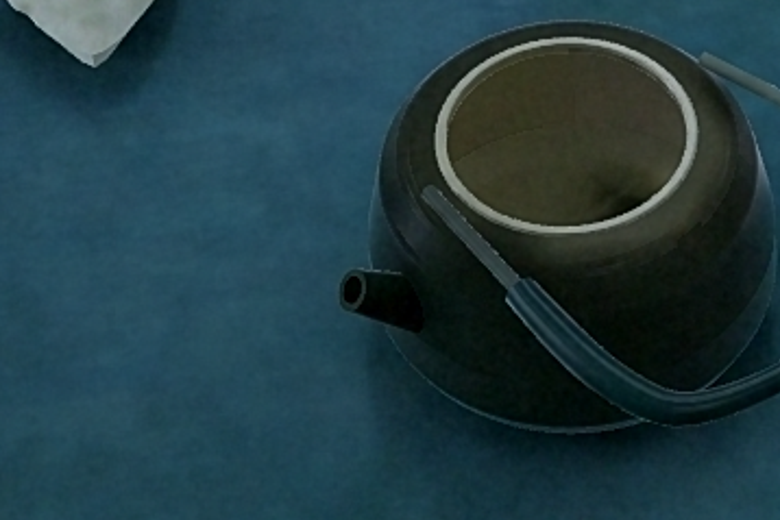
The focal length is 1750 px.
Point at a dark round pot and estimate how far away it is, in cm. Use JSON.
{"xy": [637, 281], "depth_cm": 35.4}
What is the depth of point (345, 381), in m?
0.400
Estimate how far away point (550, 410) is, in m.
0.373
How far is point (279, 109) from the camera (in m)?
0.452
